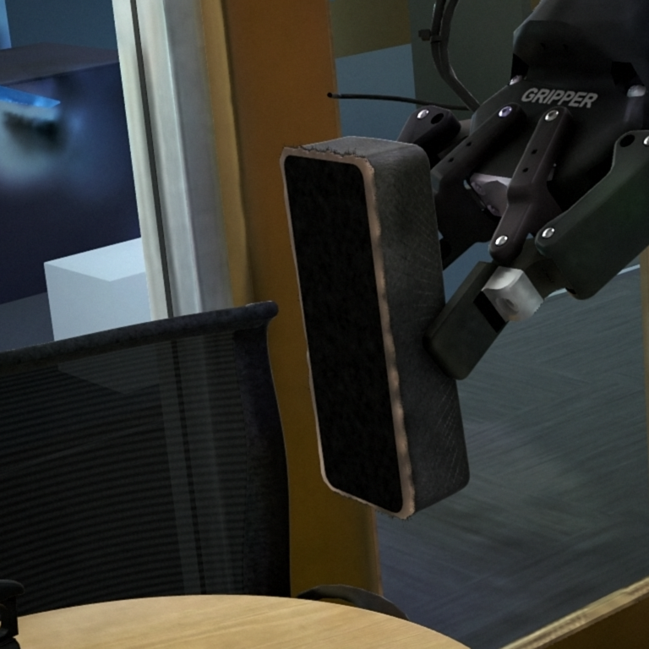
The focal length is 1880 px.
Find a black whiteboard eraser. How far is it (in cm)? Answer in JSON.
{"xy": [368, 237], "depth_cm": 61.6}
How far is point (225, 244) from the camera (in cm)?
228.2
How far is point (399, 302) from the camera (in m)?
0.62
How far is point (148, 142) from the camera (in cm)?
226.3
